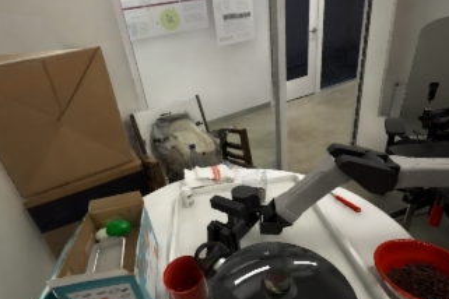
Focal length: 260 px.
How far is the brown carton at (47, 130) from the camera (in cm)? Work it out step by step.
Actual size ≈ 57.5 cm
Edges: (22, 53), (65, 182)
Size in pixels = √((65 - 22)² + (182 - 53)²) = 136 px
Depth = focal length · actual size / size in pixels = 260 · 57.5 / 136 = 109.9 cm
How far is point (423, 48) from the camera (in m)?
1.443
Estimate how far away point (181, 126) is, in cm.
142.9
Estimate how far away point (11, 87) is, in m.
1.000
